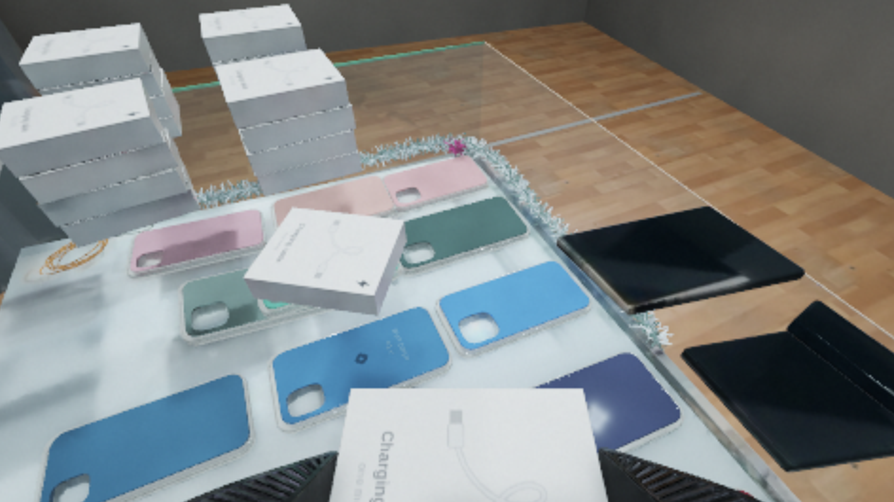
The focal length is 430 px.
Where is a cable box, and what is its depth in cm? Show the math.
Location: (273, 186)
Edge pixels: (261, 186), (359, 162)
Size in the image = √((359 − 261)² + (186 − 162)²) = 101 px
True size ≈ 7.8 cm
Distance from the camera = focal length × true size / size in the image = 430 × 7.8 / 101 = 33.2 cm
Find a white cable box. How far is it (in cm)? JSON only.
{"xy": [504, 489], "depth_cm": 12.4}
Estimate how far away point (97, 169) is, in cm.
27.2
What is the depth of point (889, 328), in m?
1.449
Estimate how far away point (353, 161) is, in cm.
35.1
